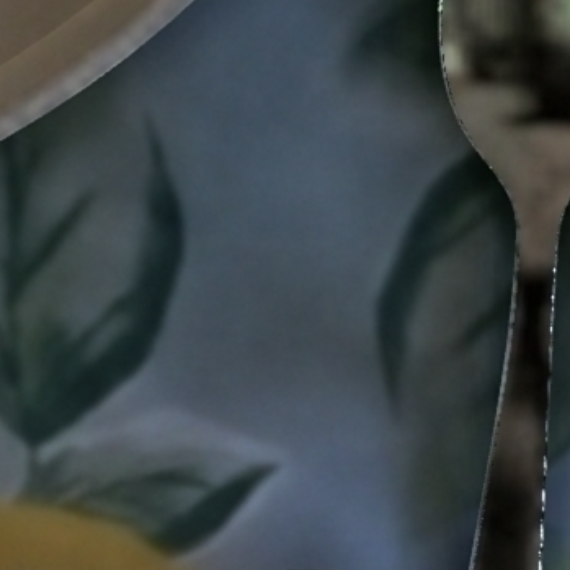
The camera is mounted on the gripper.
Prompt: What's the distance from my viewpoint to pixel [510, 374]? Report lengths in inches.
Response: 7 inches

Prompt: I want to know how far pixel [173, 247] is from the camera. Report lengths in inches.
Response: 7 inches

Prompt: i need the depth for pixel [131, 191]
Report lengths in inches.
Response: 7 inches

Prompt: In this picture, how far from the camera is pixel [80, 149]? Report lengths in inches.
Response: 7 inches

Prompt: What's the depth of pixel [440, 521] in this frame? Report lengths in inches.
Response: 7 inches

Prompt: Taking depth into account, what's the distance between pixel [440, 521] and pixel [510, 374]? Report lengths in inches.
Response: 1 inch

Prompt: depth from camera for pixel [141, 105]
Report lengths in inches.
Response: 7 inches

